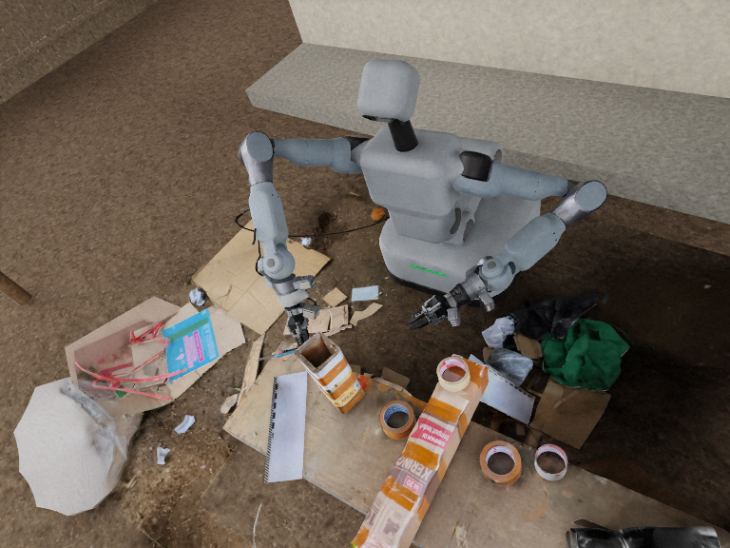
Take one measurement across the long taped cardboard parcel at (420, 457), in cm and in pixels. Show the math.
True size ≈ 13.1 cm
Opposite edges: (404, 448), (445, 471)
Apparent size = √((445 - 404)² + (471 - 448)²) = 47 px
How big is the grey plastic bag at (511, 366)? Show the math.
True size ≈ 15.2 cm
Opposite edges: (489, 355), (527, 374)
Apparent size = √((527 - 489)² + (374 - 355)²) = 42 px
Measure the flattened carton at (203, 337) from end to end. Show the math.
True size ≈ 35.7 cm
Opposite edges: (167, 356), (236, 320)
Apparent size = √((236 - 167)² + (356 - 320)²) = 78 px
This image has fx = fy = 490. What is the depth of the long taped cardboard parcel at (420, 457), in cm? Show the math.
Distance = focal length × true size / apparent size = 490 × 13.1 / 47 = 136.6 cm
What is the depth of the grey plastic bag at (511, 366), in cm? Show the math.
Distance = focal length × true size / apparent size = 490 × 15.2 / 42 = 177.3 cm
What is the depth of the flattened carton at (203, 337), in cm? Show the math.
Distance = focal length × true size / apparent size = 490 × 35.7 / 78 = 224.3 cm
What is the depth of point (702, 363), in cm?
166.3
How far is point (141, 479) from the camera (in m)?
1.849
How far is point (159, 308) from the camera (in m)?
2.473
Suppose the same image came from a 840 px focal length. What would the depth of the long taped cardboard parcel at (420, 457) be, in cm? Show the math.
Distance = focal length × true size / apparent size = 840 × 13.1 / 47 = 234.1 cm
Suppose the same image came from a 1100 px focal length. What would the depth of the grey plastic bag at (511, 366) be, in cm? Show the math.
Distance = focal length × true size / apparent size = 1100 × 15.2 / 42 = 398.1 cm
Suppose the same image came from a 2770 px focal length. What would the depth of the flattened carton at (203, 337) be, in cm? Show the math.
Distance = focal length × true size / apparent size = 2770 × 35.7 / 78 = 1267.8 cm
